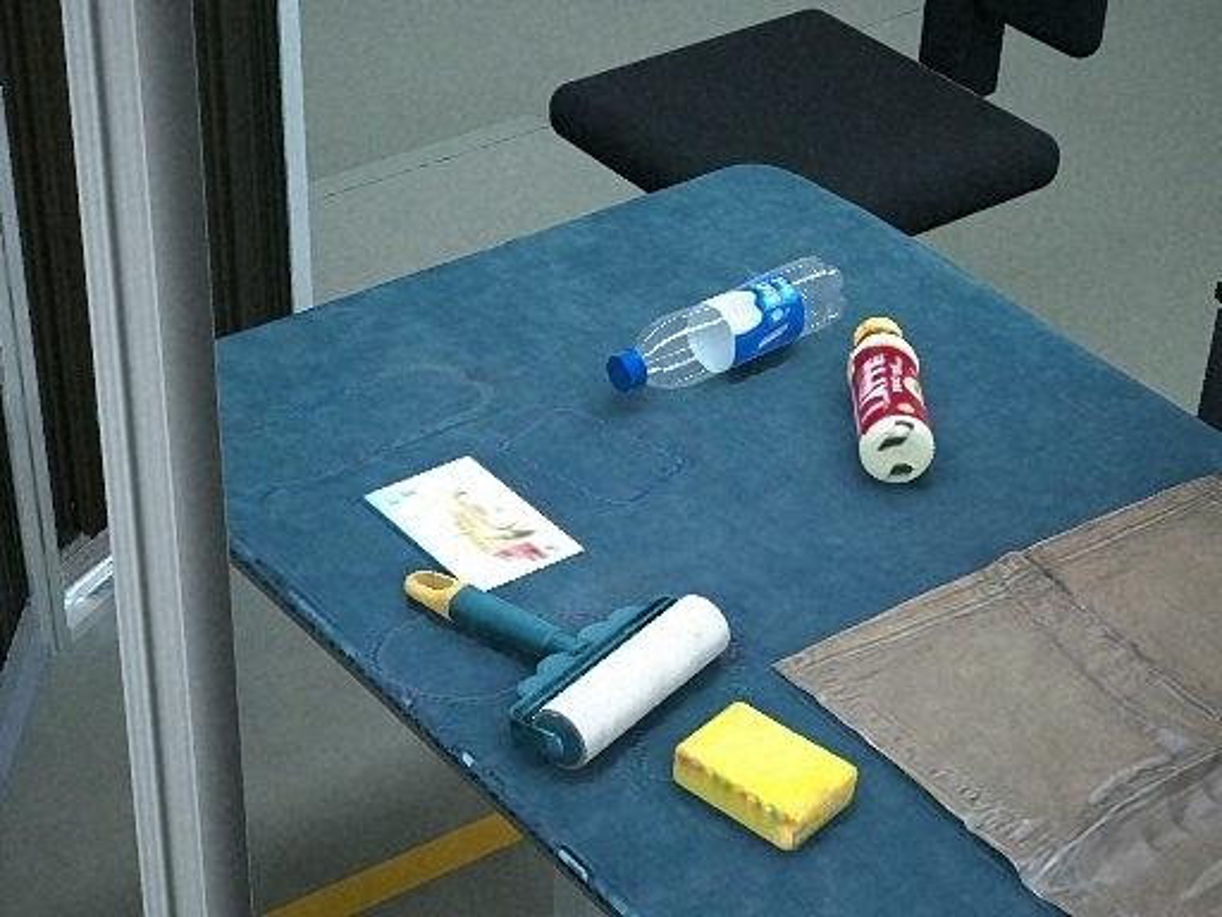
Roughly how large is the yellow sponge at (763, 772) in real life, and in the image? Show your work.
Actual size ≈ 10.3 cm
Opposite edges: (697, 731), (832, 816)
Size in pixels = √((832 - 697)² + (816 - 731)²) = 160 px
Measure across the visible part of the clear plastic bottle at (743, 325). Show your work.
Actual size ≈ 5.7 cm
Opposite edges: (728, 291), (756, 356)
Size in pixels = √((756 - 728)² + (356 - 291)²) = 71 px
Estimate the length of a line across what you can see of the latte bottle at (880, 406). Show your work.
Actual size ≈ 5.2 cm
Opposite edges: (854, 411), (923, 400)
Size in pixels = √((923 - 854)² + (411 - 400)²) = 70 px
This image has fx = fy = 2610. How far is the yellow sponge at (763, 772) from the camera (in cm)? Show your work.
Distance from the camera = focal length · actual size / size in pixels = 2610 · 10.3 / 160 = 168.0 cm
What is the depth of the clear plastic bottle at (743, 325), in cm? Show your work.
Distance from the camera = focal length · actual size / size in pixels = 2610 · 5.7 / 71 = 209.5 cm
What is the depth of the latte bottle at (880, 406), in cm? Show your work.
Distance from the camera = focal length · actual size / size in pixels = 2610 · 5.2 / 70 = 193.9 cm
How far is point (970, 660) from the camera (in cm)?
180.0
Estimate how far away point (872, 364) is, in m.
2.020
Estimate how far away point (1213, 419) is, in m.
2.257
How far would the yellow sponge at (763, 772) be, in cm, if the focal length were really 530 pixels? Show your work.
Distance from the camera = focal length · actual size / size in pixels = 530 · 10.3 / 160 = 34.1 cm
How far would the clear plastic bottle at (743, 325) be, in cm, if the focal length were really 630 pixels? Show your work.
Distance from the camera = focal length · actual size / size in pixels = 630 · 5.7 / 71 = 50.6 cm
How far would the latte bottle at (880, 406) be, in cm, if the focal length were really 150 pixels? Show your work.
Distance from the camera = focal length · actual size / size in pixels = 150 · 5.2 / 70 = 11.1 cm
